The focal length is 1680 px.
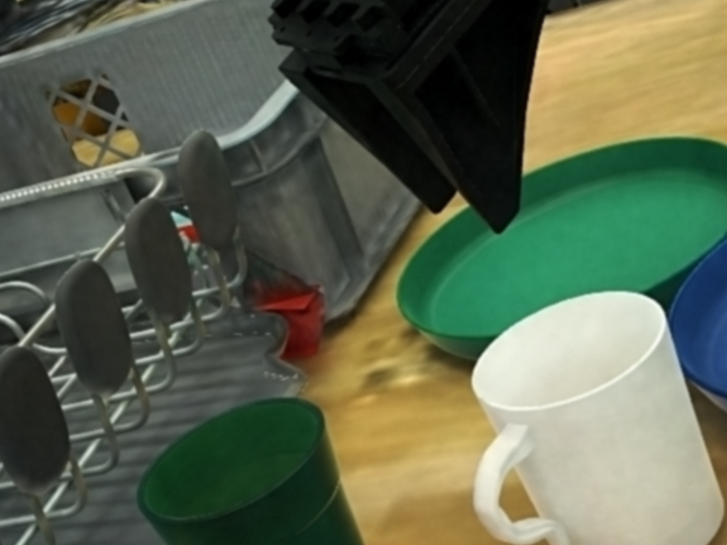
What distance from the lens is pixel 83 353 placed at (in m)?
0.693

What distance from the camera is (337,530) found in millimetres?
616

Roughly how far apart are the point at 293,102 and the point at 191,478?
279 millimetres

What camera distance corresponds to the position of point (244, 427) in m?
0.655

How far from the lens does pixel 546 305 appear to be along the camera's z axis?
806mm

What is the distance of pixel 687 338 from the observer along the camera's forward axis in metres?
0.710

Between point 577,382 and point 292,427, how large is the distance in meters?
0.111

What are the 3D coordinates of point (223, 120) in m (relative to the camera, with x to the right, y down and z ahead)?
(-0.098, -0.106, 1.173)

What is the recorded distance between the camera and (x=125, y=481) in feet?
2.554

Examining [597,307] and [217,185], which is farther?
[217,185]

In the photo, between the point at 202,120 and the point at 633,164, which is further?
the point at 202,120

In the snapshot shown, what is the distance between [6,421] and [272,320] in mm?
238

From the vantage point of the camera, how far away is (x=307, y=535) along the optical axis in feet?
1.982

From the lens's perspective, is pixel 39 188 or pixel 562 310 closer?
pixel 562 310

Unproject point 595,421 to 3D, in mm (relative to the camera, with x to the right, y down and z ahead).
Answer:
(78, 50, 563)

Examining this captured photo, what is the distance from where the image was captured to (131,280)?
896mm

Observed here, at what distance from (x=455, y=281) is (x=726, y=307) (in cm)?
17.6
